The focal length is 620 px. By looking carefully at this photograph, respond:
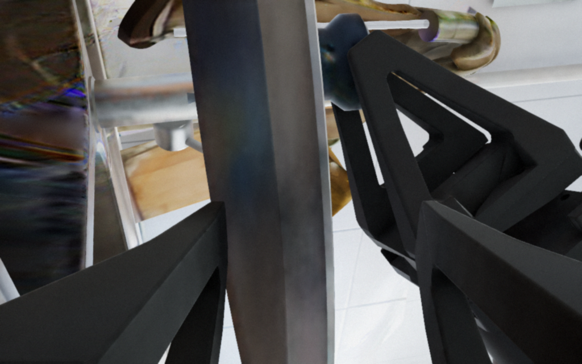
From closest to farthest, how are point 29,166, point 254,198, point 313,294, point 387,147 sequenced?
point 313,294
point 387,147
point 254,198
point 29,166

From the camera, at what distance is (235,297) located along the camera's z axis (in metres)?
0.324

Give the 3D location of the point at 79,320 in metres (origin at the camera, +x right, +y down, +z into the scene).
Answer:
(-0.021, 0.014, 0.061)

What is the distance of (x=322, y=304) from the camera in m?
0.107

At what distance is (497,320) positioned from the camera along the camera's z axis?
84 mm

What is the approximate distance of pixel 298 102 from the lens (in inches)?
3.71

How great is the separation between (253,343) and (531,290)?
0.739 ft

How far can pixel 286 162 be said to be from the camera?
99 mm

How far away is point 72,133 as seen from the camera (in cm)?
53.4

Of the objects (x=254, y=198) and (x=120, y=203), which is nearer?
(x=254, y=198)

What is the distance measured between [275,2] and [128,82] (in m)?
0.514

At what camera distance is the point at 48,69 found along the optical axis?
1.793 ft

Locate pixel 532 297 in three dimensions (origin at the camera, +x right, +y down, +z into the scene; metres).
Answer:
(0.028, 0.014, 0.073)

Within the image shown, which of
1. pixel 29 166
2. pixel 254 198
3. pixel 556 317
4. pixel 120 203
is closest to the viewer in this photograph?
pixel 556 317

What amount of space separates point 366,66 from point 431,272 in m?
0.117

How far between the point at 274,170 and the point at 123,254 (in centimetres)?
19.2

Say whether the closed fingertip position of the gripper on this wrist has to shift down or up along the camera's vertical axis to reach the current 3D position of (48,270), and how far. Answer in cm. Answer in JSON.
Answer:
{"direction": "down", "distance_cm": 5.3}

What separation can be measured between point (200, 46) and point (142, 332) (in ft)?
0.991

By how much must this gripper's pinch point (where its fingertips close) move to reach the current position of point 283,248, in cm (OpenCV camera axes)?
(-0.8, 0.2, -2.1)

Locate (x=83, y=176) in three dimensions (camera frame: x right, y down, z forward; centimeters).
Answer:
(-16.8, -0.5, 50.2)

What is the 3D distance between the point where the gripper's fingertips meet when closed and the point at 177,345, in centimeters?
3.9

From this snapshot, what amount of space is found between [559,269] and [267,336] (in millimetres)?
201

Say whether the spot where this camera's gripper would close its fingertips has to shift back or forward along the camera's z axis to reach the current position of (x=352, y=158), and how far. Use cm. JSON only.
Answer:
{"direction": "forward", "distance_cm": 13.6}

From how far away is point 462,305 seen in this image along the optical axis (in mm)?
114

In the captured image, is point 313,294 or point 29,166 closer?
point 313,294

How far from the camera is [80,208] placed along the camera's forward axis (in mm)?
477
